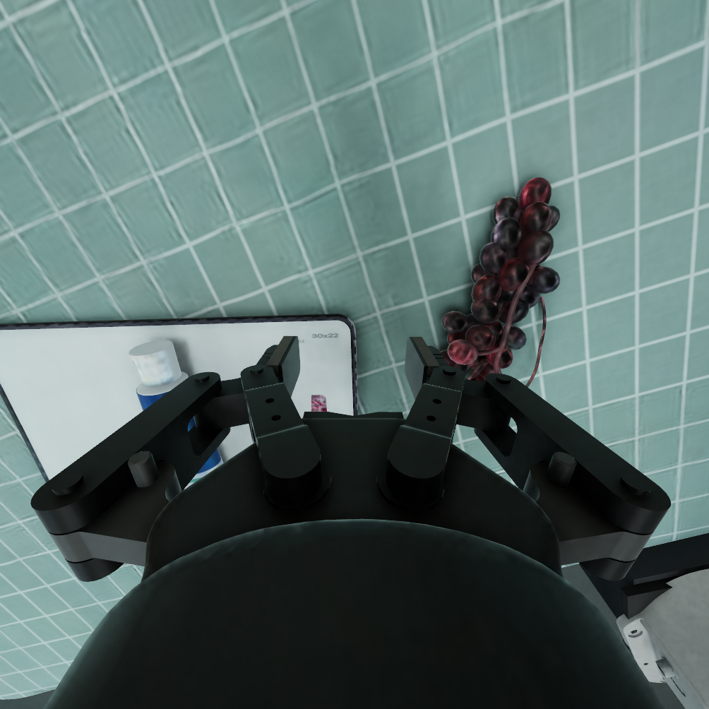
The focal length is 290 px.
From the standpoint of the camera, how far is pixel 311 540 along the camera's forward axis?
0.03 meters

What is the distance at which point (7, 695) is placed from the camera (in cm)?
43.7

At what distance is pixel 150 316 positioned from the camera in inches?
9.09

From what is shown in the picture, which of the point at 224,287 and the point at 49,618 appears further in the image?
the point at 49,618

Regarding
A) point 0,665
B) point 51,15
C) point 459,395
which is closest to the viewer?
point 459,395

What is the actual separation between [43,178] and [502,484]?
0.31 meters

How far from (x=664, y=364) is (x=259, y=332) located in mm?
335

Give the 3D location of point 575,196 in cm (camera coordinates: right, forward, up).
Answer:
(15.1, 20.2, 10.8)

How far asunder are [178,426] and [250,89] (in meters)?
0.21

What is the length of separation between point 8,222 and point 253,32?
0.21m

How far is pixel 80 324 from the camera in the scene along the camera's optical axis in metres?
0.23

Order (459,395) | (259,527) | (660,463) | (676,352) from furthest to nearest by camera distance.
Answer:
(660,463), (676,352), (459,395), (259,527)

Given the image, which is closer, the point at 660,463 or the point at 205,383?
the point at 205,383

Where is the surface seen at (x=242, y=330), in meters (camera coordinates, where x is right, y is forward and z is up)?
(-0.088, 0.229, 0.018)

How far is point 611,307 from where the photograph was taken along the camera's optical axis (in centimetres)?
23.0

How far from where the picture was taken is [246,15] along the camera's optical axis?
168mm

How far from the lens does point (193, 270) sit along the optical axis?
21.9 centimetres

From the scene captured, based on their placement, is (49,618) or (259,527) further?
(49,618)

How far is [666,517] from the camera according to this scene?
1.019ft

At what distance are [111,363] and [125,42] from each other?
211 millimetres

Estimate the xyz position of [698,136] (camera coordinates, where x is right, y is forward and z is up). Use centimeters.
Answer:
(22.1, 19.0, 14.0)

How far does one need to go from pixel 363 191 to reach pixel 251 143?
7.8 centimetres

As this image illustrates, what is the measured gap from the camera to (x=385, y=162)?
19.4cm
